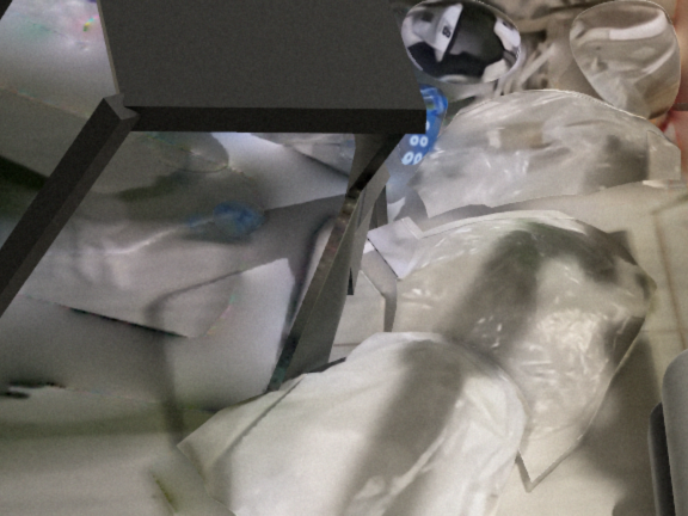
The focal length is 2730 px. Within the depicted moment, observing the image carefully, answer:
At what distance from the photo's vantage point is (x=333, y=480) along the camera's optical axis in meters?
2.664

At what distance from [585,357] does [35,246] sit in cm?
60.3

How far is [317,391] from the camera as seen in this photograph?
2.760 m

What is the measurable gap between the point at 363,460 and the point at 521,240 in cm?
33.6

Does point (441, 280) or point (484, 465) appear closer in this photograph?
point (484, 465)

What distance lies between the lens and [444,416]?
2.711m

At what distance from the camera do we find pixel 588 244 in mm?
2937

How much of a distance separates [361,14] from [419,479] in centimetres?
45.5

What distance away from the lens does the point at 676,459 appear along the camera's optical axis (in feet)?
8.264

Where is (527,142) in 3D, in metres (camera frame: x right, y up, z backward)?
(0.200, 0.126, -2.980)

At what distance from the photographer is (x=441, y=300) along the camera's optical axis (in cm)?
286.7

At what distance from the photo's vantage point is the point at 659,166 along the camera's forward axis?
9.878 ft

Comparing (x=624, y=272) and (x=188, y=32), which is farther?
(x=624, y=272)

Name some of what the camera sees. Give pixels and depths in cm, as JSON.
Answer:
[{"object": "clear plastic bag", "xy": [502, 274], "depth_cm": 284.5}, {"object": "crumpled plastic bag", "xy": [579, 142], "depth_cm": 298.2}, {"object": "black stool", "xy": [191, 61], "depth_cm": 256.4}]

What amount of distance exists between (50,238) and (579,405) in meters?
0.580

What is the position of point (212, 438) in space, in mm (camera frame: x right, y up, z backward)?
(-132, -181, -2729)

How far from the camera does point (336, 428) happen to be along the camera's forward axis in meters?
2.696

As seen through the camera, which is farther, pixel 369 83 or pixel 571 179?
pixel 571 179
